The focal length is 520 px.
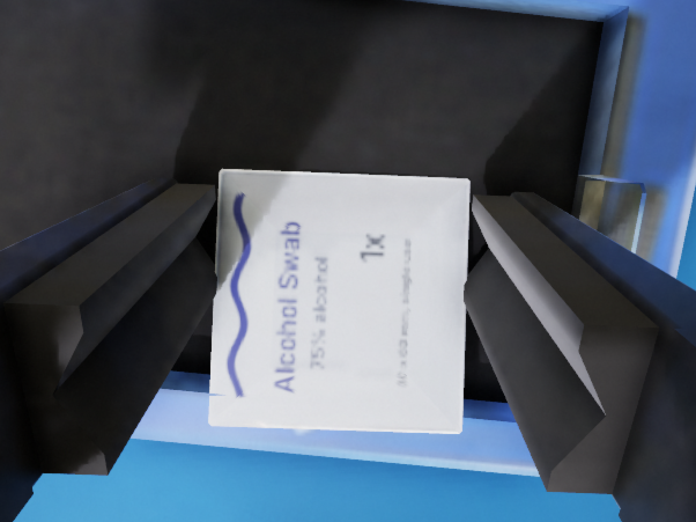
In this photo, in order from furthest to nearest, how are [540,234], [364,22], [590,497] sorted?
1. [590,497]
2. [364,22]
3. [540,234]

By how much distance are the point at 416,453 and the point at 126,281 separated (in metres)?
0.07

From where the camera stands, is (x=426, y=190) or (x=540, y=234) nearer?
(x=540, y=234)

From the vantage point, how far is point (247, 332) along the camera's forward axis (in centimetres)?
10.5

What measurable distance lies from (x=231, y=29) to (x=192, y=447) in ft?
0.31

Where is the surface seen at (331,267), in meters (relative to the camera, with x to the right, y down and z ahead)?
(-0.003, 0.001, 0.106)

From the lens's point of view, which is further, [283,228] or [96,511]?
[96,511]

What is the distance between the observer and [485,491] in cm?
12.5

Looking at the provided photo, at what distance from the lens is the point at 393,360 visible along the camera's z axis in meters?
0.10

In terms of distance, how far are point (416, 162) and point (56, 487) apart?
114mm

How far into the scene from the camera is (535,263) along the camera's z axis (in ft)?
0.22

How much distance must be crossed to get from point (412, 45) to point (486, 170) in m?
0.03

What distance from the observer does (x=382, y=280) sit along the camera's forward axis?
0.347 feet

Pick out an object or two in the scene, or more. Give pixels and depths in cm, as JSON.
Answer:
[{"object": "white alcohol swab packet", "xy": [380, 293], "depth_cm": 10.6}]

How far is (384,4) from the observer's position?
0.338 ft

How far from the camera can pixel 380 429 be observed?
106mm

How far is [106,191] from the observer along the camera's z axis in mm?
109

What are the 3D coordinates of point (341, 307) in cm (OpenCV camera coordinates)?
(-0.1, 0.9, 10.6)
